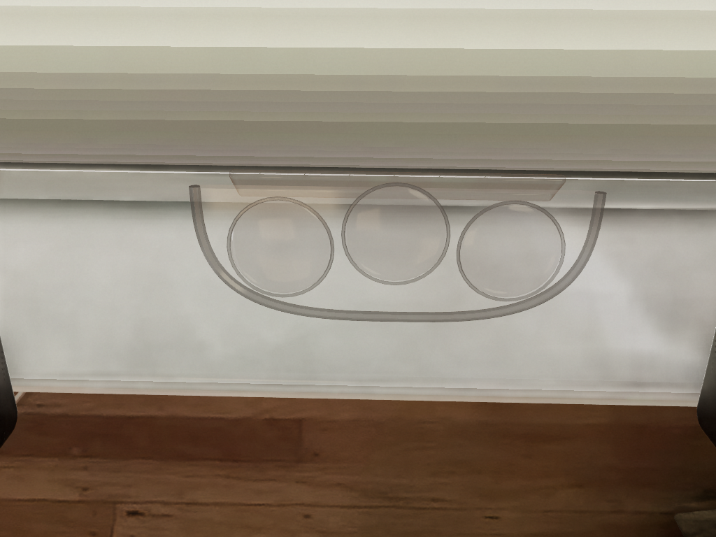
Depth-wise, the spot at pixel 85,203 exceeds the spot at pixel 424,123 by 37mm.
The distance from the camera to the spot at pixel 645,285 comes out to 114mm.
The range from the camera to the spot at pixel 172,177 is 93mm.
